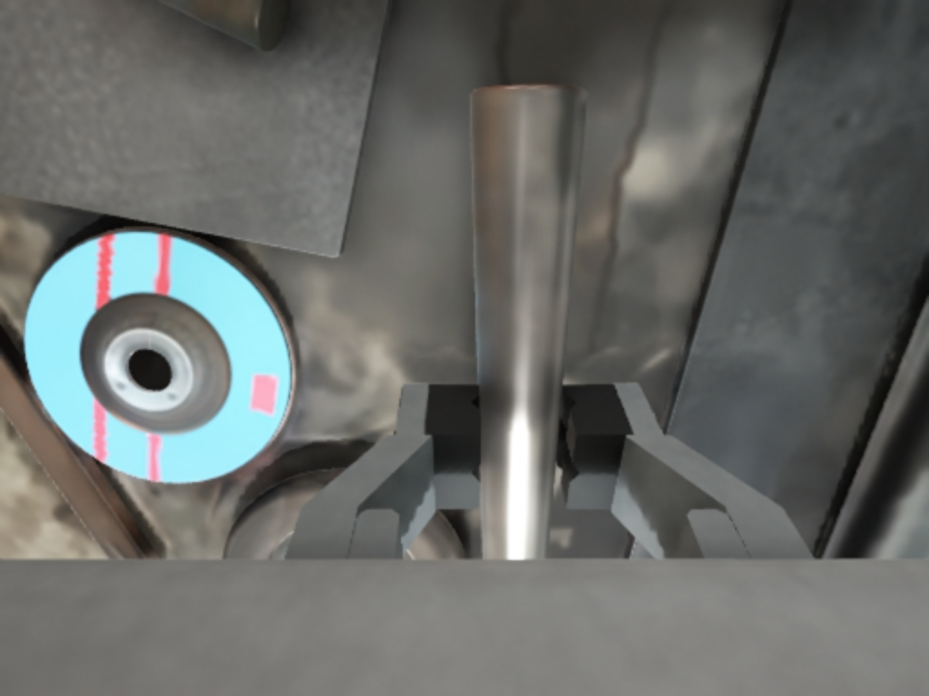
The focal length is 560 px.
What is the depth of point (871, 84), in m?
0.16
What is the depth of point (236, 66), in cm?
15.5
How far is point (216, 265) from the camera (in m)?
0.17
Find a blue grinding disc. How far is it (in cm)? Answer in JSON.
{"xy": [149, 290], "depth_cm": 17.0}
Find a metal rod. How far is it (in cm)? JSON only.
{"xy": [512, 372], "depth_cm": 9.7}
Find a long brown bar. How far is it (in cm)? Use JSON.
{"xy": [22, 408], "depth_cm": 18.3}
